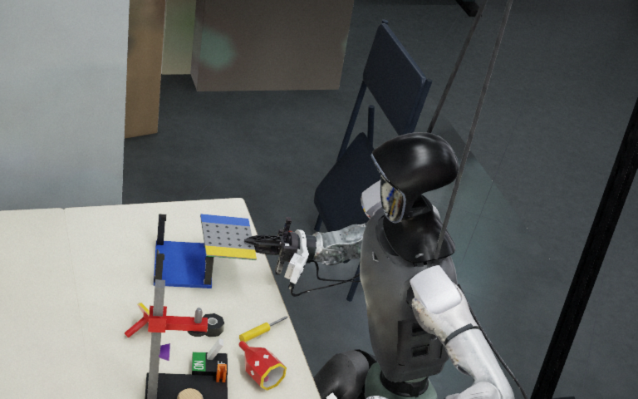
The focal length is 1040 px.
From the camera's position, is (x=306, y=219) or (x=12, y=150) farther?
(x=306, y=219)

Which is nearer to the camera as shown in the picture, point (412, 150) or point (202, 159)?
point (412, 150)

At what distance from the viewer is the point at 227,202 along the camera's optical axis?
2.339 m

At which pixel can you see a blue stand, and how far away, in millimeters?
(193, 273), 2101 millimeters

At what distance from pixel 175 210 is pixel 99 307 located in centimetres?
36.2

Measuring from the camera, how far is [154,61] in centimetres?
381.6

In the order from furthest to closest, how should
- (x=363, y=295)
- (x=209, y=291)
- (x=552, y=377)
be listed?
(x=363, y=295)
(x=552, y=377)
(x=209, y=291)

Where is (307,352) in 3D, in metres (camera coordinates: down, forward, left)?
(0.457, 3.107, 0.034)

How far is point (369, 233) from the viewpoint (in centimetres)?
185.5

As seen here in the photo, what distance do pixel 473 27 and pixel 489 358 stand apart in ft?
1.706

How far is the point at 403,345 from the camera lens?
182.6 centimetres

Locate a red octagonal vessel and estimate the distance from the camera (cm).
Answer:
(271, 367), 184.1 cm

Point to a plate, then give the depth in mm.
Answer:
(229, 242), 2044 mm

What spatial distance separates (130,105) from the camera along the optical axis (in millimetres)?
3869

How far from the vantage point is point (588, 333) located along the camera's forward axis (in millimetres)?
3369

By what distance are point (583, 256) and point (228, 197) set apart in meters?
1.505

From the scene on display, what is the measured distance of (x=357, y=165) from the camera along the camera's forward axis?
337.3 centimetres

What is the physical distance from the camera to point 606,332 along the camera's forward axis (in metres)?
3.386

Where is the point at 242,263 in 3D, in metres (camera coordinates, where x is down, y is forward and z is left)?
(0.134, 2.162, 0.159)

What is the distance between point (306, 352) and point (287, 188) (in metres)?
0.875
